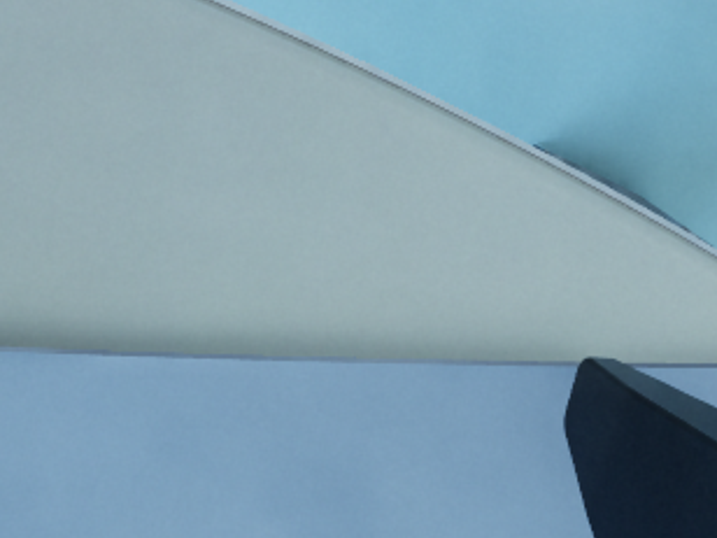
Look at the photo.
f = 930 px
(1) What's the distance to pixel (329, 529) from the camera position? Use centimetres. Leave out the unit.
Solution: 17.1
(2) Estimate the camera's range to pixel (522, 487). Use centimetres. Leave out the unit.
Solution: 17.3
(3) Any idea how far pixel (185, 390) is from pixel (178, 436)? Use centimetres. Leave out the unit.
Solution: 0.9
(4) What's the distance to pixel (266, 441) from the camera position? Use centimetres. Leave out the unit.
Solution: 16.3
(5) If I'm looking through this camera, how far away is pixel (178, 436)? Use centimetres. Leave out the unit.
Solution: 16.0
